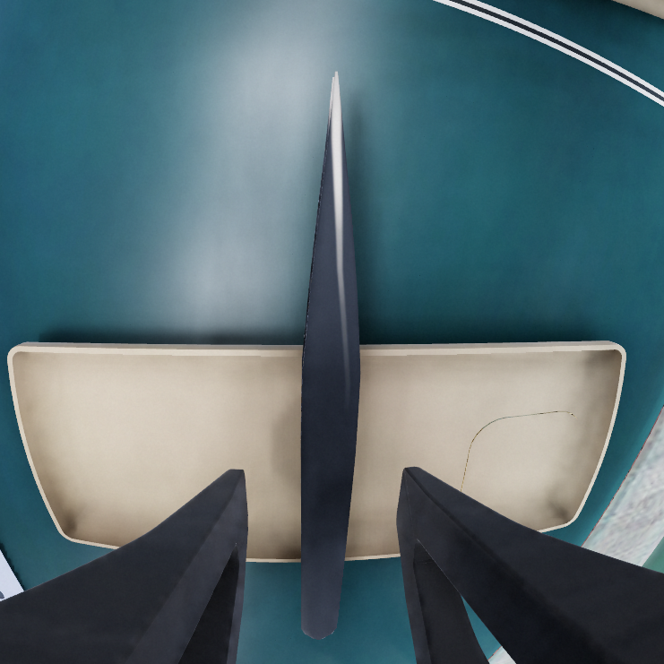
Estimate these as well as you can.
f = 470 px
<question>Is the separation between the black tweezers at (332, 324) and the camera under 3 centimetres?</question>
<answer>No.</answer>
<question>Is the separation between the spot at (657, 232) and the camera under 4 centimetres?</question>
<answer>No.</answer>
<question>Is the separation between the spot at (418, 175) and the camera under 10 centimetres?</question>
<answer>Yes.</answer>
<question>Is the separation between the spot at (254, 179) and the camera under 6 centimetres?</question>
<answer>No.</answer>
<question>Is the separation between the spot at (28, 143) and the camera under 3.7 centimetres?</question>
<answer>No.</answer>
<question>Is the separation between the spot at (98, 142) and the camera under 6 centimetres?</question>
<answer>No.</answer>
